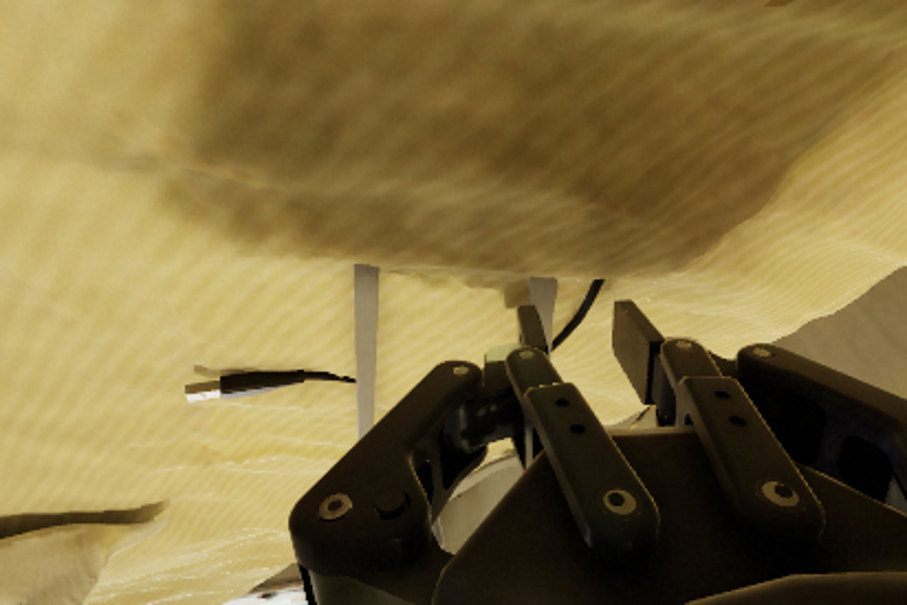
Prompt: Must the end effector translate rightward to align with the black cable located at [227, 388]?
Response: No

Prompt: Determine if the end effector, advanced 100 millimeters along its pointing direction, would still be short of the point at [412, 381].
Response: No

Prompt: Can you tell me the distance from the gripper's fingers to the point at [194, 529]? (Unit: mm) Just the number.
Response: 349

